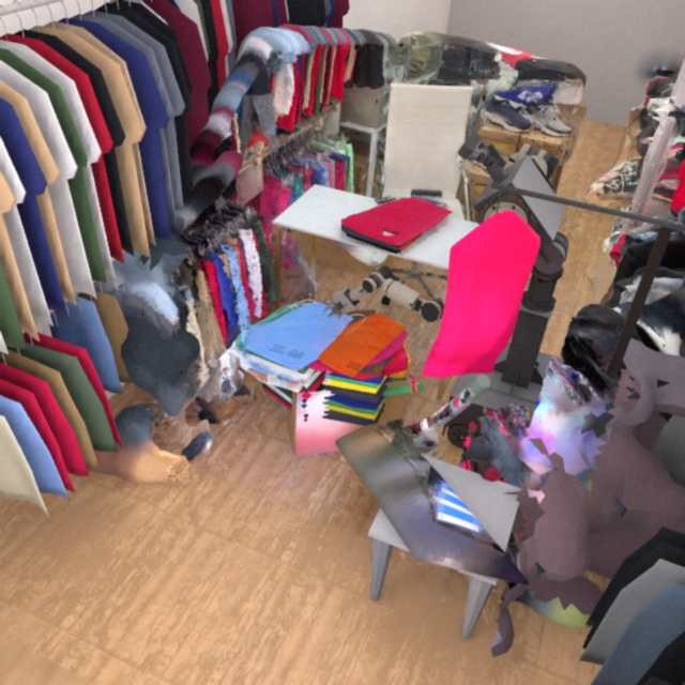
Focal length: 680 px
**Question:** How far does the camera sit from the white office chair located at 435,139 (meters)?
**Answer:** approximately 3.78m

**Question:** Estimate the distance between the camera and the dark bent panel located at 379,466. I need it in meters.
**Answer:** approximately 2.32m

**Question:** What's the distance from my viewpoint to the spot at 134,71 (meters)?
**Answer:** approximately 2.06m

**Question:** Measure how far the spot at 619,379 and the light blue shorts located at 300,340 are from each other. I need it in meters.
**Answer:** approximately 1.20m

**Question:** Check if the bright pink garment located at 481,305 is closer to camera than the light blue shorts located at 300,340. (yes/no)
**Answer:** yes

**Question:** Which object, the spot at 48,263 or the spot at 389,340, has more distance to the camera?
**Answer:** the spot at 389,340

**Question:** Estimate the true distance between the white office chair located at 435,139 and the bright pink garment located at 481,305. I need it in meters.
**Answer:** approximately 1.93m

